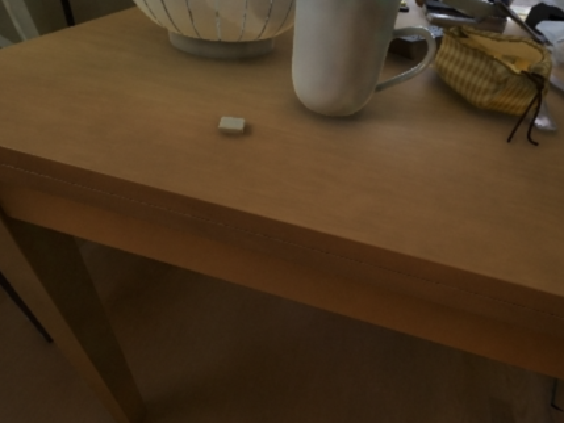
Camera distance of the spot at (235, 11) (inches)? Answer: 13.3in
Between the spot at (331, 323) and the checkered bag at pixel (454, 59), which is nearer the lens? Answer: The checkered bag at pixel (454, 59)
Between the white mug at pixel (329, 42) and the spot at (527, 285), which is at greater depth? Answer: The white mug at pixel (329, 42)
Tell me whether the spot at (454, 317) is closer to the camera than the spot at (318, 359). True or false? Answer: True
Does the spot at (330, 355) or the spot at (510, 360) sit farther from the camera? Answer: The spot at (330, 355)
Estimate the real-world distance between the spot at (331, 323) and the checkered bag at pixel (454, 59). Report lengths in inches. Answer: 31.7in
What distance separates the spot at (510, 360) from the white mug at pixel (329, 42) (inches)? Answer: 11.1in
Checking: how far is the spot at (318, 359) from the spot at (235, 11) (inches)? Answer: 33.3in
